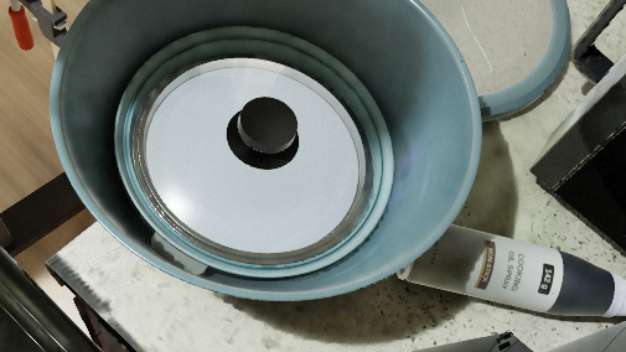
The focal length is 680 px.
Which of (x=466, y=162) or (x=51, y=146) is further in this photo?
(x=51, y=146)

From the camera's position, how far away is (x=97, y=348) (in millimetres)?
439

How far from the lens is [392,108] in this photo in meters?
0.575

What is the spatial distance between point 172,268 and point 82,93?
162mm

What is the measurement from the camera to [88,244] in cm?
52.7

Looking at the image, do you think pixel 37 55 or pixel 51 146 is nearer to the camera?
pixel 51 146

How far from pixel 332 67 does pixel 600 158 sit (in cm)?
23.1

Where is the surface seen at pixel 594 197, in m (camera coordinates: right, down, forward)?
(0.235, 0.018, 0.568)

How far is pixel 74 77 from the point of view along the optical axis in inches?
18.59

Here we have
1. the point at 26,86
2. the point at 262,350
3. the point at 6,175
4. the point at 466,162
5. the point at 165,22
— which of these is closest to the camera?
the point at 466,162

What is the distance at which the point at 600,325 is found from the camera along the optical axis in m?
0.573

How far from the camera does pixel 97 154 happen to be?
19.39 inches

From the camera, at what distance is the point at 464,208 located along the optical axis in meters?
0.602

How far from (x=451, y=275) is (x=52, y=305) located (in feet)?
0.948

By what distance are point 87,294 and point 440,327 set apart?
277mm

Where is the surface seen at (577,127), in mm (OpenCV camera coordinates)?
(207, -38, 535)

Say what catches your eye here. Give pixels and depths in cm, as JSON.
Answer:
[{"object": "blue bowl", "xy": [317, 9], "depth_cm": 57.8}]

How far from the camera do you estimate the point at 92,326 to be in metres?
0.574
